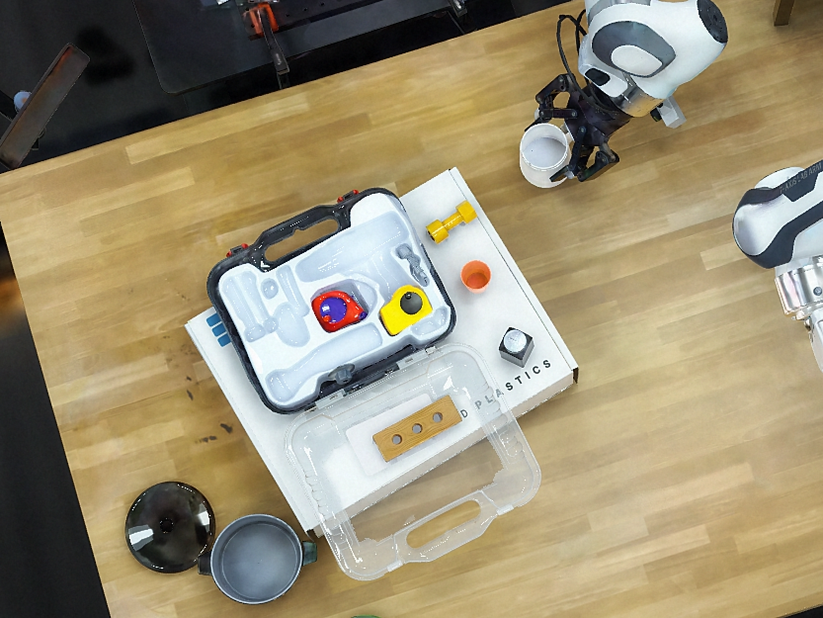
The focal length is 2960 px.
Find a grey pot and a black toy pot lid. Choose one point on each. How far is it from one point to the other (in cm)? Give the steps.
Grey pot: at (241, 555), depth ≈ 400.5 cm
Black toy pot lid: at (176, 537), depth ≈ 399.7 cm
Difference in the image plane ≈ 9.1 cm
Depth difference = 400.5 - 399.7 = 0.8 cm
Distance = √(difference in the image plane² + depth difference²) = √(9.1² + 0.8²) = 9.1 cm
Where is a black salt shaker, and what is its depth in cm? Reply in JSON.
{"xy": [518, 354], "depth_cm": 388.9}
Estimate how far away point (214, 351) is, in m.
3.953
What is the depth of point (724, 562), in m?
3.996
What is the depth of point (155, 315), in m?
4.081
